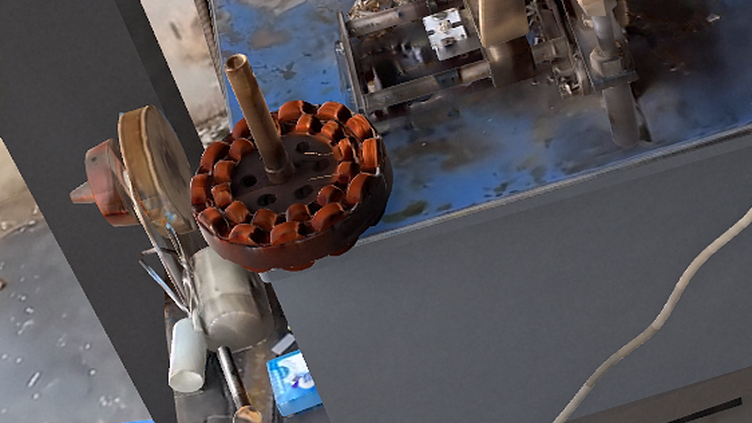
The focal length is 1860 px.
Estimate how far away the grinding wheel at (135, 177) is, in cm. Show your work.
Actual size ≈ 10.6 cm
Edge pixels: (71, 196), (188, 163)
Size in pixels = √((188 - 71)² + (196 - 163)²) = 122 px
Distance from the camera = focal length · actual size / size in pixels = 1860 · 10.6 / 122 = 161.6 cm
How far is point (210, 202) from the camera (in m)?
1.199
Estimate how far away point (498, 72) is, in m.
1.244
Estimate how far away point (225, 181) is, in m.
1.210
